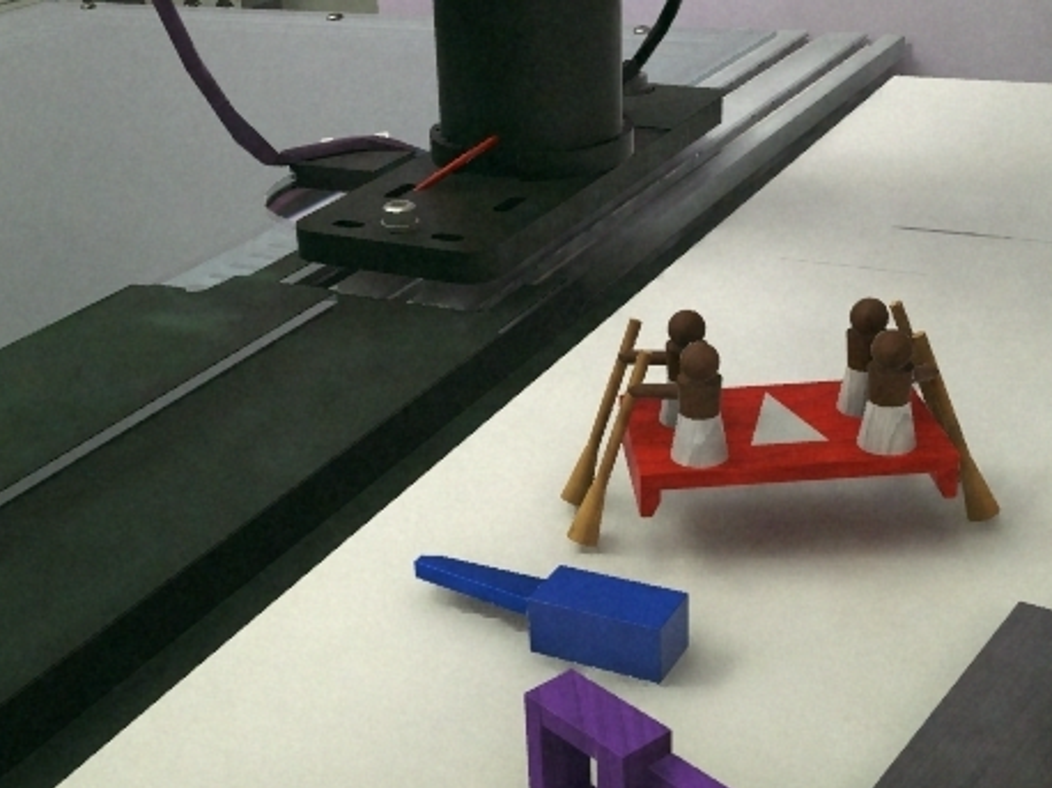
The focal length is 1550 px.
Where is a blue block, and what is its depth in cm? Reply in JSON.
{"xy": [591, 607], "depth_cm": 28.7}
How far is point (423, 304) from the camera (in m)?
0.467
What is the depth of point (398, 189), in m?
0.508
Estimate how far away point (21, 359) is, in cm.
43.5
